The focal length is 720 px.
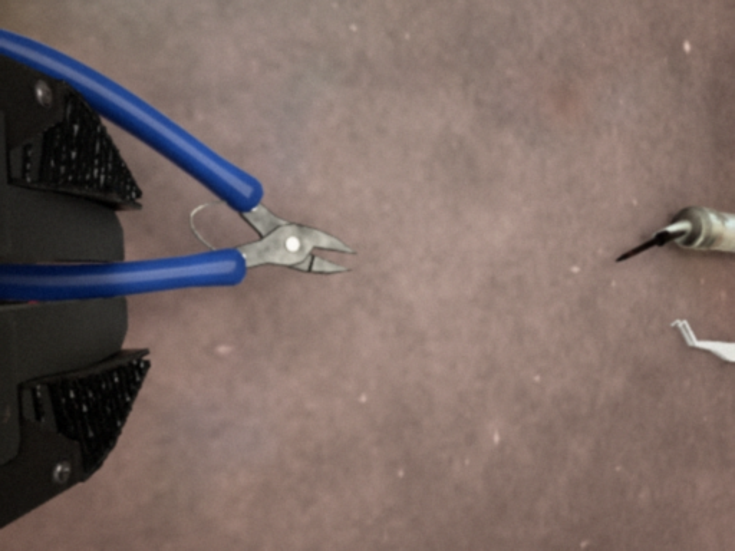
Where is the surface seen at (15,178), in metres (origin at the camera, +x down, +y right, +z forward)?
(-0.018, -0.065, 0.134)

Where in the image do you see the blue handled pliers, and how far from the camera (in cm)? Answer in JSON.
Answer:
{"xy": [42, 284], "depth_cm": 18.1}

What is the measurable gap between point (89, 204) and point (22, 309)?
4.4cm

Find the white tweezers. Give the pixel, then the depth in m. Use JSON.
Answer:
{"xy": [729, 349], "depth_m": 0.378}

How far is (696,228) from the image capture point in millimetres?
345

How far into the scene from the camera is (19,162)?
0.137m

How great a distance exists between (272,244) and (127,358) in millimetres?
57

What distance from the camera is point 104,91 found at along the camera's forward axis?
19.0cm

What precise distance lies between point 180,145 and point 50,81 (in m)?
0.053

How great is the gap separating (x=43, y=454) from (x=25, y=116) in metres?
0.065

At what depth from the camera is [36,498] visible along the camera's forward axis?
0.447ft

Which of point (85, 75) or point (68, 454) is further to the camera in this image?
point (85, 75)

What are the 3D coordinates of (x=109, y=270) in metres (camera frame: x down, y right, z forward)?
(-0.001, -0.068, 0.190)

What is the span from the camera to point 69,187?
0.152 meters

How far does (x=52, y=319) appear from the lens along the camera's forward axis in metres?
0.148

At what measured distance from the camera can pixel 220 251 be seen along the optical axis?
20.6 cm

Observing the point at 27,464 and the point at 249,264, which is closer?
the point at 27,464

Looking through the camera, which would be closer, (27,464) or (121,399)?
(27,464)

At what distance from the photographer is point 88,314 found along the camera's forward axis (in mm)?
168
